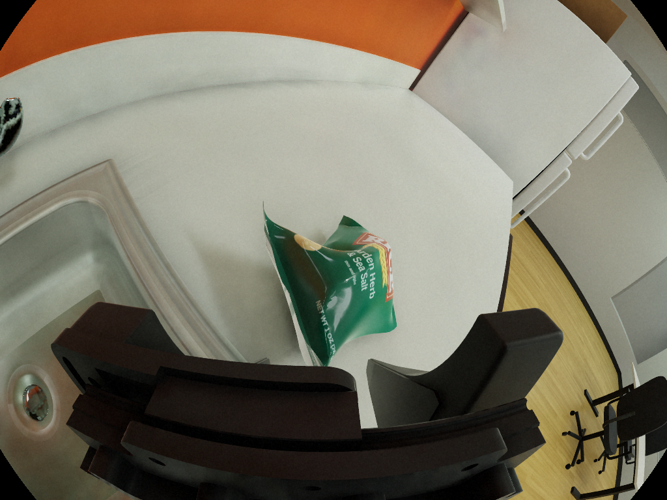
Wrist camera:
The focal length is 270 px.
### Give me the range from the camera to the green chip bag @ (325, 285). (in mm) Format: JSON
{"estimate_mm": 164}

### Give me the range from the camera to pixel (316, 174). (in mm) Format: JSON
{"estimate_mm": 349}

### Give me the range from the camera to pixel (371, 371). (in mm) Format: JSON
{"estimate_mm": 134}

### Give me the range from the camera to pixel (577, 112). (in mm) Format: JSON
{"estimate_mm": 659}

